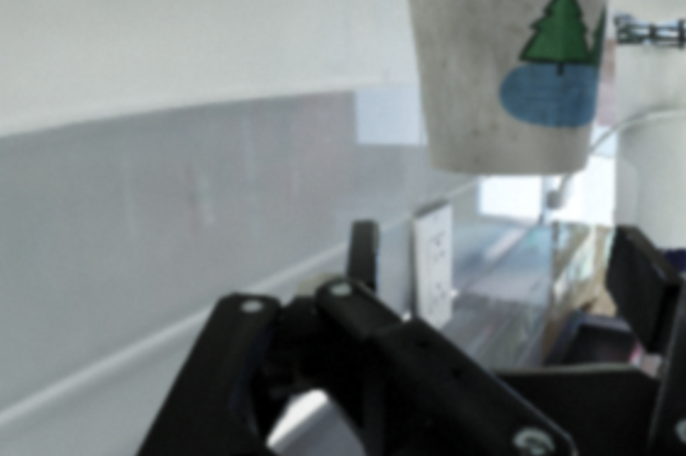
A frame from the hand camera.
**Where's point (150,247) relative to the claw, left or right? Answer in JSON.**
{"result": "left"}

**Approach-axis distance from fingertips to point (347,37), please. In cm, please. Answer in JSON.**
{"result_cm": 20.0}

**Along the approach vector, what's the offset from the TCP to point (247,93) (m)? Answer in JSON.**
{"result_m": 0.116}

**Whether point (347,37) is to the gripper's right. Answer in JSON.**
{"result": false}

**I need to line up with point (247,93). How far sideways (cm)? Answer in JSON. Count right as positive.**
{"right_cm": -9.9}

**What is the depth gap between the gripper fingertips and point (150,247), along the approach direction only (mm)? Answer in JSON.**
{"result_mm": 57}

